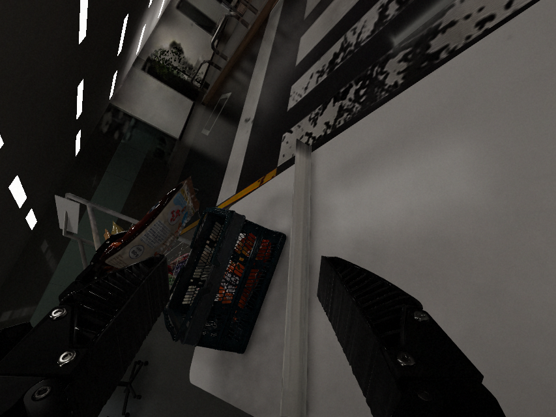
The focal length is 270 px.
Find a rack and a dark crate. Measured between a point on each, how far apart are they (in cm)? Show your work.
Rack: at (65, 215), depth ≈ 141.7 cm
Dark crate: at (245, 325), depth ≈ 65.9 cm
Gap across the image ≈ 100.4 cm
Depth gap = 141.7 - 65.9 = 75.8 cm
Distance = √(gap across the image² + depth gap²) = √(100.4² + 75.8²) = 125.8 cm
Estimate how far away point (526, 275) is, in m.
0.28
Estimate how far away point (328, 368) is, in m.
0.43
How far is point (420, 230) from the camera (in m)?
0.39
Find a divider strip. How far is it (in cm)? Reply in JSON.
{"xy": [298, 276], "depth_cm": 54.0}
